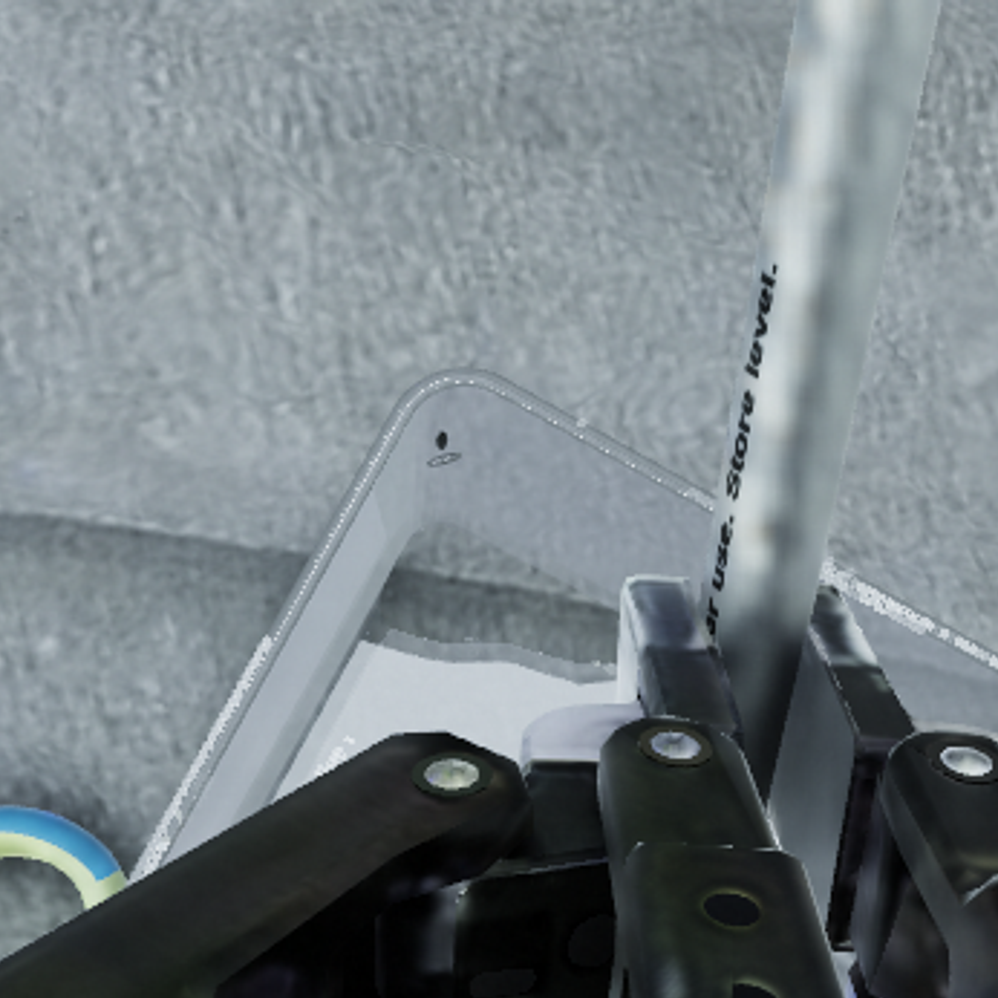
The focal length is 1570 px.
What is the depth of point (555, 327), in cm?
27.3
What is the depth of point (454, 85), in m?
0.271
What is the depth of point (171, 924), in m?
0.099
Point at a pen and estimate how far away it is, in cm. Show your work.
Location: (762, 535)
Edges: (735, 382), (856, 407)
Apparent span = √((856 − 735)² + (407 − 382)²) = 124 px
Physical span ≈ 1.1 cm
Depth = focal length × physical span / apparent span = 1570 × 1.1 / 124 = 13.9 cm
